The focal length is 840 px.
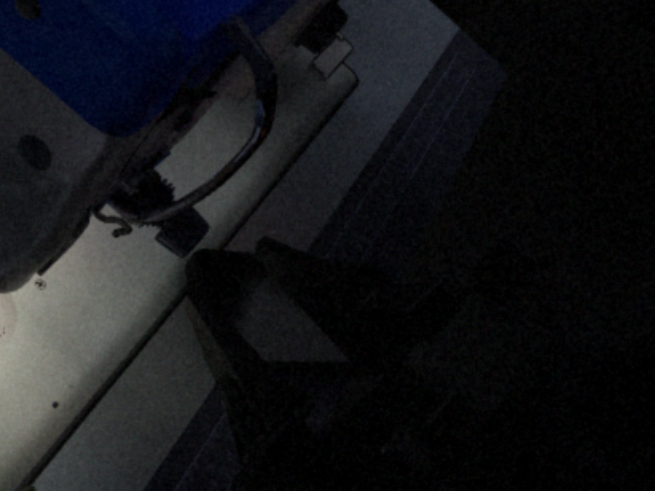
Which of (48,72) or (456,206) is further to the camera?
(456,206)

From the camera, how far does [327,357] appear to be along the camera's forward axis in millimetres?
524

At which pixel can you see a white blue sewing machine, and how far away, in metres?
(139, 61), 0.244 metres

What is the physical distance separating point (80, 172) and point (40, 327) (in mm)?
179

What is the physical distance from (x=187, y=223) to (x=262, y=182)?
0.244m

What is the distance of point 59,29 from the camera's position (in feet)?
0.806

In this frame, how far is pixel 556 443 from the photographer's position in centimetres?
63.5

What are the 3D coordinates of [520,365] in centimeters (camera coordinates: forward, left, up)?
(26.7, -5.8, -3.6)

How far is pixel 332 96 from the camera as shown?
0.699m

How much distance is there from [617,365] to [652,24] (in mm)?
249

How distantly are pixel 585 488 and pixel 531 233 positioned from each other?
165.0 cm

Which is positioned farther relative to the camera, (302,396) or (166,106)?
(302,396)

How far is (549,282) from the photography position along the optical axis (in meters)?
2.175

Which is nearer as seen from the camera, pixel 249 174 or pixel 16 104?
pixel 16 104

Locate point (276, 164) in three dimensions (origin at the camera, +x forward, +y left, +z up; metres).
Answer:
(0.611, 0.037, 0.059)

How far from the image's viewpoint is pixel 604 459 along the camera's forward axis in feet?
2.157

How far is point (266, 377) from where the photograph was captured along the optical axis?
319mm

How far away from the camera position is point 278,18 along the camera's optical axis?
0.355 meters
